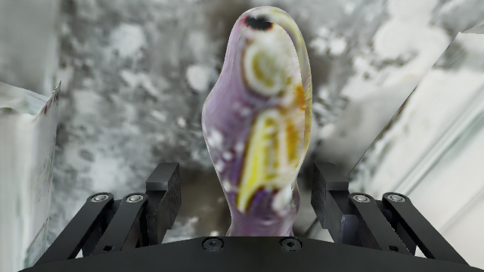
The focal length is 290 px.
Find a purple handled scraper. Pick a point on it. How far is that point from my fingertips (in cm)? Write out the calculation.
Where the fingertips would meet: pixel (246, 188), depth ≈ 11.4 cm
Purple handled scraper: pixel (268, 130), depth ≈ 8.3 cm
Ahead = object depth - fingertip depth = 8.3 - 11.4 = -3.1 cm
Right of the fingertips ≈ 0.6 cm
Down from the fingertips ≈ -2.2 cm
Straight-line distance = √(ahead² + right² + down²) = √((-3.1)² + 0.6² + (-2.2)²) = 3.8 cm
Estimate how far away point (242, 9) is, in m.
0.091
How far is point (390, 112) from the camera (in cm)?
10.8
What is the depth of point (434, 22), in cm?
9.3
